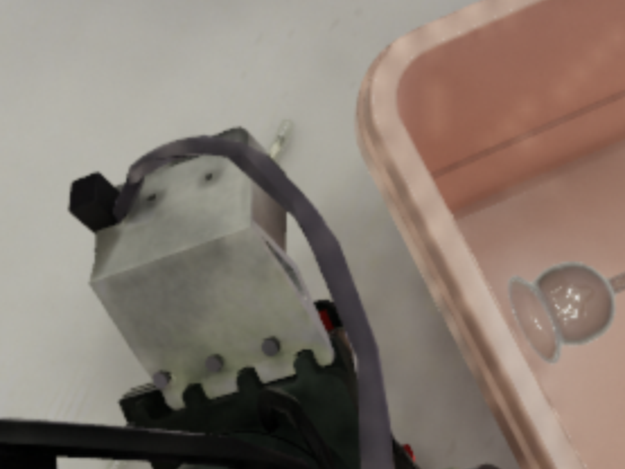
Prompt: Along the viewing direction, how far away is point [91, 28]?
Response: 525 mm

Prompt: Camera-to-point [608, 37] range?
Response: 414 mm

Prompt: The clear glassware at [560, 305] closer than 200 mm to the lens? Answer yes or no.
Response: no

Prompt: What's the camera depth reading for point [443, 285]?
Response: 350 mm

